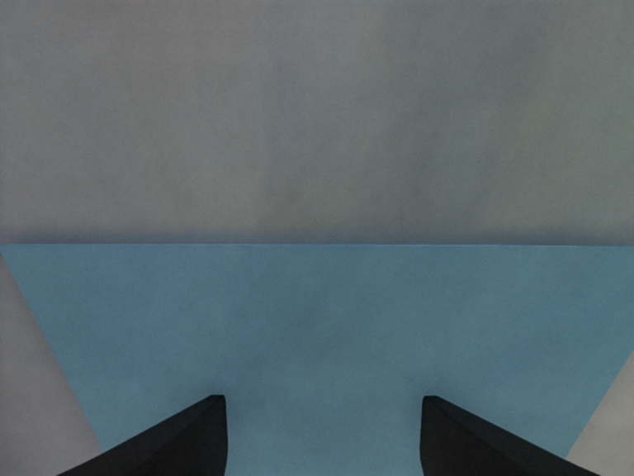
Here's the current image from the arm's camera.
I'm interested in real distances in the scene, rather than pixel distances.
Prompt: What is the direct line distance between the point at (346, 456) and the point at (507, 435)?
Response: around 1.8 inches

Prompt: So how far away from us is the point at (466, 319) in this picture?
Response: around 2.4 inches

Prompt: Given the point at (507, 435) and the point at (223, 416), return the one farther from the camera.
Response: the point at (223, 416)

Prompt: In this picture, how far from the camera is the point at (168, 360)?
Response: around 2.6 inches

